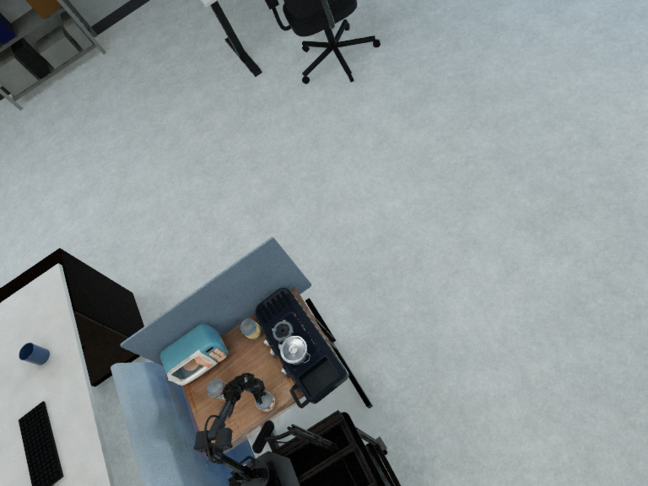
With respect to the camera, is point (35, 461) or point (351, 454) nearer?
point (351, 454)

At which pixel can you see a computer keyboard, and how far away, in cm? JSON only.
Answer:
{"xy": [44, 442], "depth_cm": 195.1}

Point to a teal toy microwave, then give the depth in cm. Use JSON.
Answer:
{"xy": [193, 344], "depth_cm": 179.3}

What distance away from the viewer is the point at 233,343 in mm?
1915

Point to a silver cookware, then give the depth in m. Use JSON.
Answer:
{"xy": [298, 348], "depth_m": 1.713}

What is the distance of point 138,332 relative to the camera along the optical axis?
1700 mm

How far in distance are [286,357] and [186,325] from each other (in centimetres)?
40.8

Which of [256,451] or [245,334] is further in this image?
[245,334]

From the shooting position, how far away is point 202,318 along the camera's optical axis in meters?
1.829

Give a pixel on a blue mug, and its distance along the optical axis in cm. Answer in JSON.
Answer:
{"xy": [25, 354], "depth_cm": 215.4}

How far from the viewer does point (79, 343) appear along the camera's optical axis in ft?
7.193

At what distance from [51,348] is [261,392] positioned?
3.823 ft

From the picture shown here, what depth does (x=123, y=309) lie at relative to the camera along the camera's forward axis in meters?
2.895

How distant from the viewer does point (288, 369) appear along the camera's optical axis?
5.725ft

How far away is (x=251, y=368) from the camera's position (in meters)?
1.838

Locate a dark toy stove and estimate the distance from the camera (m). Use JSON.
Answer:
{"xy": [278, 313], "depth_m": 1.869}

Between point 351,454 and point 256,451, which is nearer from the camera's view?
point 256,451

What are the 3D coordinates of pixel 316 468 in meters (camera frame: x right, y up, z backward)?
(-0.024, -0.763, -1.622)

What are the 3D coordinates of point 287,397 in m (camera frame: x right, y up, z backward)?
(-0.133, -0.560, -1.737)

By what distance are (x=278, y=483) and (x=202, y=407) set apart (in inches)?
16.72

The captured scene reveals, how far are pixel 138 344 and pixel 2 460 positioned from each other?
88.7cm

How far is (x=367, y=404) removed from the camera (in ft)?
7.561
